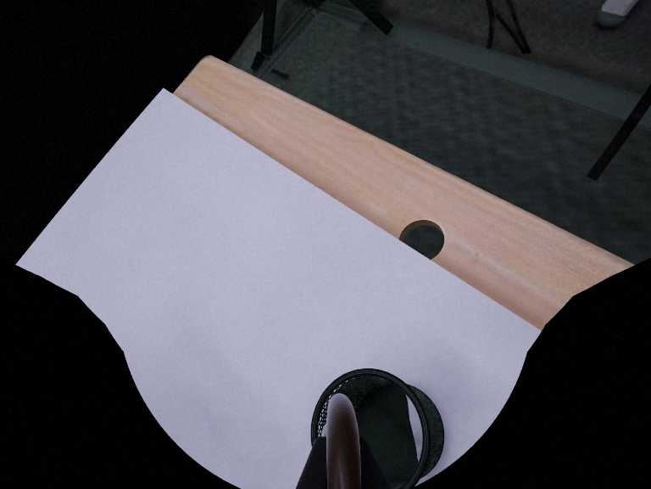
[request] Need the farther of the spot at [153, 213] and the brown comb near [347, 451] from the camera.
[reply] spot at [153, 213]
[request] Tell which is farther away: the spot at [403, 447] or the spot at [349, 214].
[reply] spot at [349, 214]
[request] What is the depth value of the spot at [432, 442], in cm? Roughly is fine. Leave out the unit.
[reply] 32
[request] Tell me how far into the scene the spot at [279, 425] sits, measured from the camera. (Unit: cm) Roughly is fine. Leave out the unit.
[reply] 43
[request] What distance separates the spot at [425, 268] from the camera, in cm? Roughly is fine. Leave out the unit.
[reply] 43
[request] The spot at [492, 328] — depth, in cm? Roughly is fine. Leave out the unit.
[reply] 38
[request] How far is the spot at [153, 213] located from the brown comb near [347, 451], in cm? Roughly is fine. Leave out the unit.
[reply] 61
